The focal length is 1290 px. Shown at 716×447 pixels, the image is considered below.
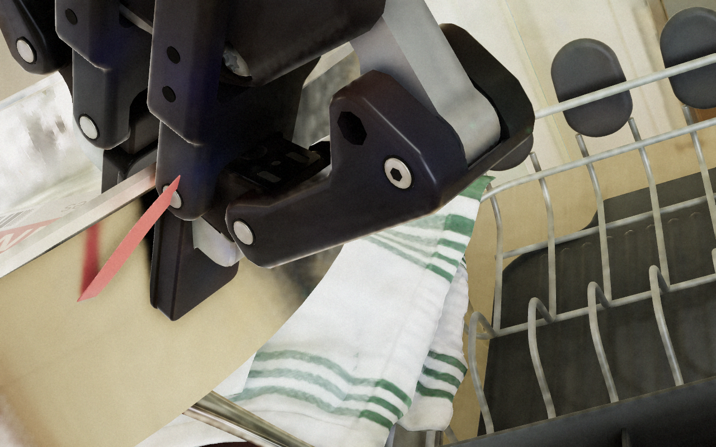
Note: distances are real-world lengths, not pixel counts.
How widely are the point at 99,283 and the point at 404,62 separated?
94 millimetres

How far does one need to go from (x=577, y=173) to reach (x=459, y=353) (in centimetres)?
34.5

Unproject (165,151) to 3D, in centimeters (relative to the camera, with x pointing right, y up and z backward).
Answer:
(-3.5, 1.3, -23.6)

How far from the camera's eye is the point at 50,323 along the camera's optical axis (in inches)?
10.38

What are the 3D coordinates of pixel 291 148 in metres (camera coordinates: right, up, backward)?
(-0.013, 0.014, -0.242)

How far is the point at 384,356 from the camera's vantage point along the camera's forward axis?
555 mm

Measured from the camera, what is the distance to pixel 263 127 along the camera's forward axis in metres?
0.239

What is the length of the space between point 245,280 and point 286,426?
220 millimetres

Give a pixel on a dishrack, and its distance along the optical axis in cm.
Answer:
(685, 34), 70.2 cm

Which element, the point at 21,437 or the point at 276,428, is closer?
the point at 21,437

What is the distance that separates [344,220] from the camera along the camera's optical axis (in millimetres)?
210

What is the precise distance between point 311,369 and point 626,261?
26.0 cm

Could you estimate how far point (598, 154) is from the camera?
0.718 meters

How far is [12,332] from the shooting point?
0.852ft

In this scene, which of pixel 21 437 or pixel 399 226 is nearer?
pixel 21 437

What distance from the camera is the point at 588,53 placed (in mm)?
716

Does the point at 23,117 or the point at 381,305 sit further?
the point at 381,305

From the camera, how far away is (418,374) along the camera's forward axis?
1.829 ft
